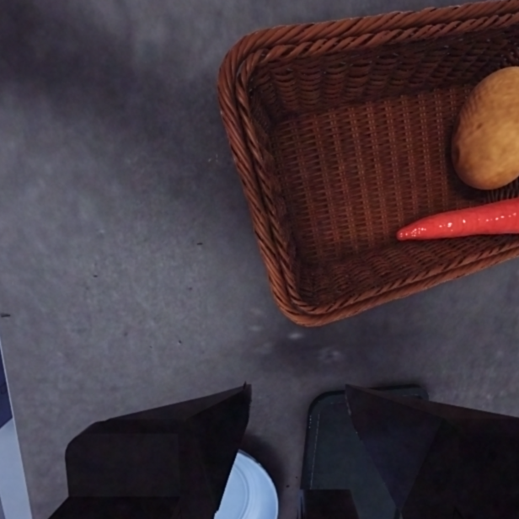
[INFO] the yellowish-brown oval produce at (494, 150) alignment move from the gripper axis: 16 centimeters right / 16 centimeters up.
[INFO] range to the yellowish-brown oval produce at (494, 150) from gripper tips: 24 centimeters.
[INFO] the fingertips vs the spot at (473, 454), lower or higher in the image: Higher.
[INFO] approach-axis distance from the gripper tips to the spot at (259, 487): 12 centimeters.
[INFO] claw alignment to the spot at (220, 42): 6 centimeters left / 24 centimeters up.
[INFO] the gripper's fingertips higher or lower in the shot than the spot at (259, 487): Higher.
